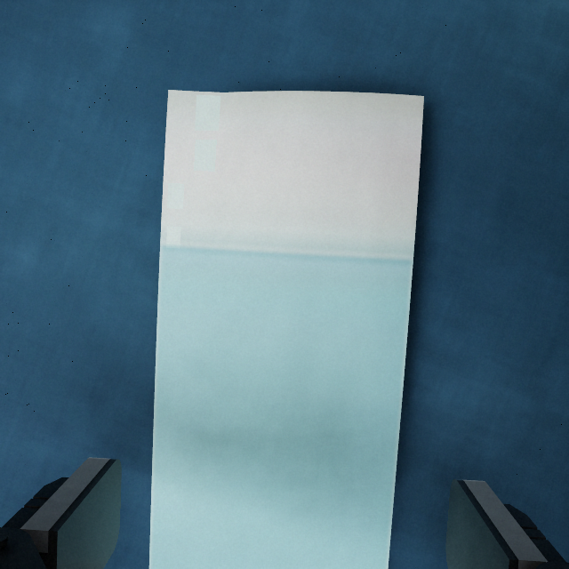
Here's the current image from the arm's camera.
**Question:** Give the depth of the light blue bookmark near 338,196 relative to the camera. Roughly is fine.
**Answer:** 6 inches.

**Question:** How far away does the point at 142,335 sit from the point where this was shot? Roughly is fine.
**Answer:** 6 inches.

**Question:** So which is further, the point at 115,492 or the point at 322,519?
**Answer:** The point at 322,519.

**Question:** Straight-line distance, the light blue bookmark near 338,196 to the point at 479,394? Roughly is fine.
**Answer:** 3 inches.

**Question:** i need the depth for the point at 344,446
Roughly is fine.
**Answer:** 6 inches.

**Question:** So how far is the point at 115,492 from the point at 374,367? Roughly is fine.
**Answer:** 3 inches.

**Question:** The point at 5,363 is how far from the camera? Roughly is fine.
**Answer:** 7 inches.

